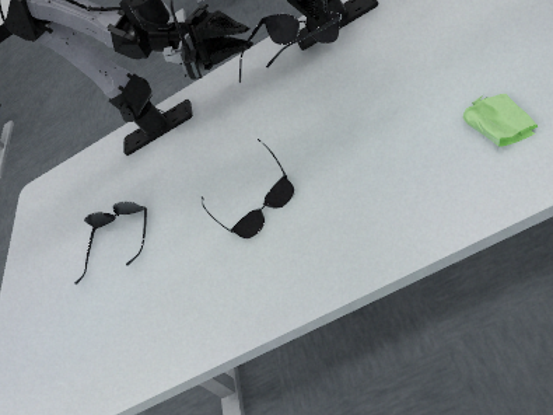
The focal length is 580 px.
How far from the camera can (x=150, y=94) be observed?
53.76 inches

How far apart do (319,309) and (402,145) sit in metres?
0.324

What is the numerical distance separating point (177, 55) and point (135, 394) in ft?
1.909

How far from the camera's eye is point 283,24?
3.469ft

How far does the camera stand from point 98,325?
3.731 feet

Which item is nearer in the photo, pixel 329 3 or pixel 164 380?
pixel 164 380

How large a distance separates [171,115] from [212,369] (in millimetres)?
706

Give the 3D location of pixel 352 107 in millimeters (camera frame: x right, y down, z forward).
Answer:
(148, -196, 1128)

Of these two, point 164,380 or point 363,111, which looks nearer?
point 164,380

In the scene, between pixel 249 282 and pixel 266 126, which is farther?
pixel 266 126

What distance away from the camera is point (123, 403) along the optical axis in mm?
992

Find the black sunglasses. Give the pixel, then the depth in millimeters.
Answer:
(119, 206), 1261 millimeters

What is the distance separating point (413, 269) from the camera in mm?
852

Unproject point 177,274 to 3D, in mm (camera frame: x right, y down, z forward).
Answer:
(-188, 126, 1108)

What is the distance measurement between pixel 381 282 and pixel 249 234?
0.290m

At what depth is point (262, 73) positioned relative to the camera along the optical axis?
1354 mm

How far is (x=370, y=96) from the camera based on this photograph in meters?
1.120

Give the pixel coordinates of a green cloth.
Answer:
(506, 122)

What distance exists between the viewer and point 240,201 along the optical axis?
1.137 m
